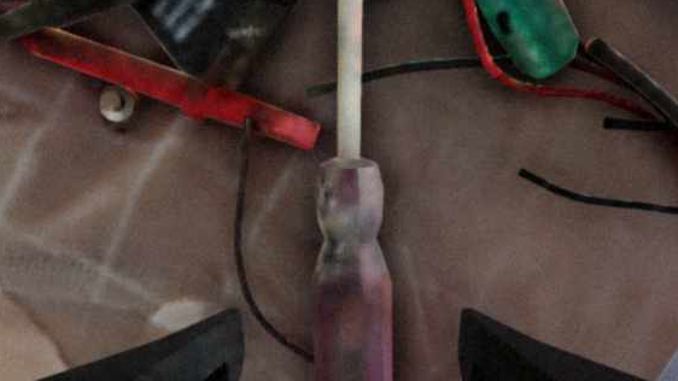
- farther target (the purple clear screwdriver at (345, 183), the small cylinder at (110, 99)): small cylinder
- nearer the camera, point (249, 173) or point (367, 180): point (367, 180)
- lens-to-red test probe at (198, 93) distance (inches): 5.6
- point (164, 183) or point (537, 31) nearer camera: point (537, 31)
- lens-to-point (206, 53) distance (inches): 4.8
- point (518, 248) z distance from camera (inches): 5.9
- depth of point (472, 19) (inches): 4.5
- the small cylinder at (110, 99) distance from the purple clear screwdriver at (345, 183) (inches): 3.0
